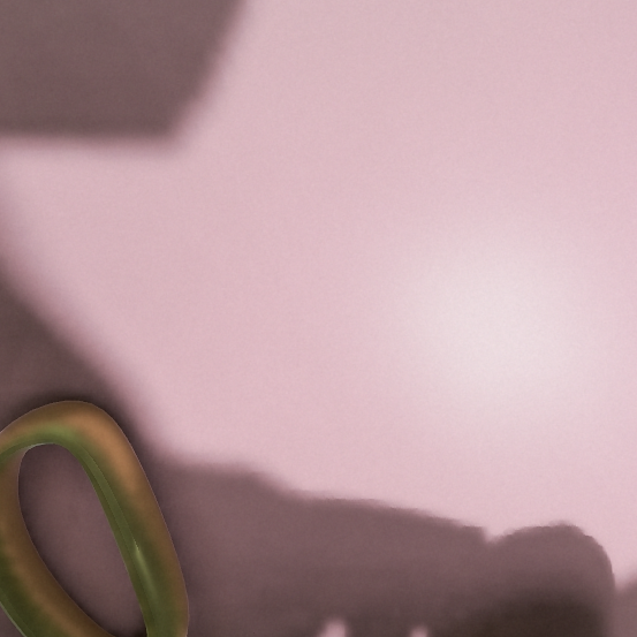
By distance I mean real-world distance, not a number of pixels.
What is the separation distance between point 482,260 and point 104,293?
0.064m

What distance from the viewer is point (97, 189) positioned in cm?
6.9

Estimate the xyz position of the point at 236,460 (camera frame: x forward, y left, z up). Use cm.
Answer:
(8.5, 1.6, -2.7)

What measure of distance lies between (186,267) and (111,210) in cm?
1.5

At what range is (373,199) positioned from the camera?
0.231 ft

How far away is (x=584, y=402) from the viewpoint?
3.24 inches

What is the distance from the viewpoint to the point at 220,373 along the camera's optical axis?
0.261 feet

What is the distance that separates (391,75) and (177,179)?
0.117 feet

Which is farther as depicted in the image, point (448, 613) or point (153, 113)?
point (448, 613)

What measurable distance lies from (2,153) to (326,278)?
5.4cm

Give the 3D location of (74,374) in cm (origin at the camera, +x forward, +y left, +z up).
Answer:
(7.9, 4.4, -1.0)

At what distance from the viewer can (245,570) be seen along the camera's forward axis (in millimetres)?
94

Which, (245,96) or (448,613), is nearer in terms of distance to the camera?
(245,96)

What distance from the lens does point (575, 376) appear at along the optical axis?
0.265 feet

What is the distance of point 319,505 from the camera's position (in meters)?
0.089

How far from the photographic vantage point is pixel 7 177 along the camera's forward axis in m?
0.069

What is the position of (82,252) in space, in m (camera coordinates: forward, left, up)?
(0.073, 0.039, 0.011)

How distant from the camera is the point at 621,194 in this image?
0.071 meters

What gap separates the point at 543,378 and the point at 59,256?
3.39 inches

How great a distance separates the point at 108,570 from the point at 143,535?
0.081 ft

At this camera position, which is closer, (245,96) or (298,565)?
(245,96)
